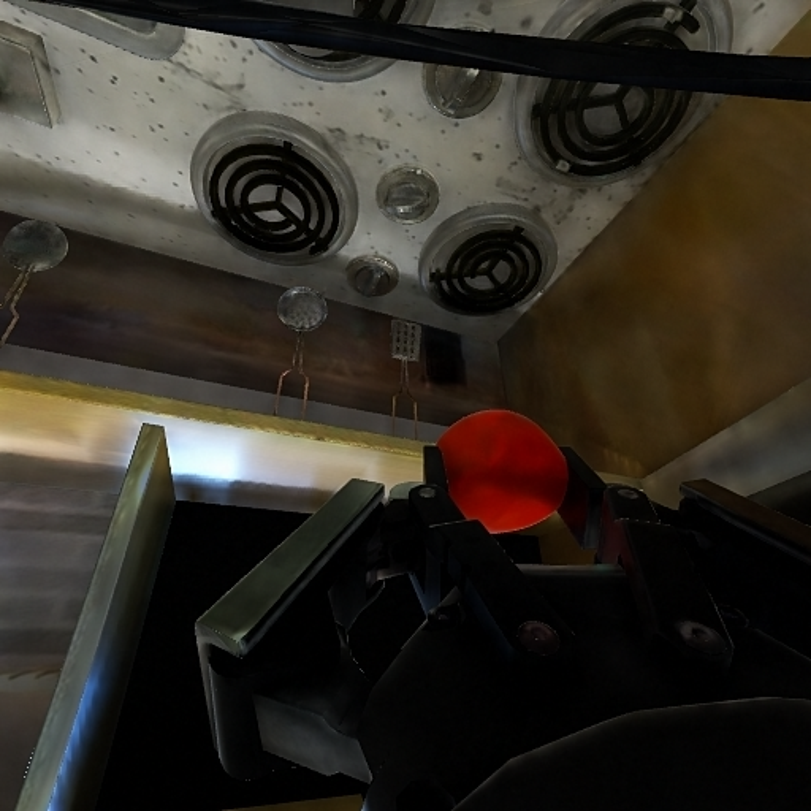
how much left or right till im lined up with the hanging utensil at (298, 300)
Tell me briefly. Something like 132 millimeters left.
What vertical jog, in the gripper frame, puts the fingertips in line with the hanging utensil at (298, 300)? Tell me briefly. It's 47 millimeters up.
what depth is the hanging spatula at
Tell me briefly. Looks like 399 millimeters.
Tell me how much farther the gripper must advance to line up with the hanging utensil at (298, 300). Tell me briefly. Estimated 236 millimeters.
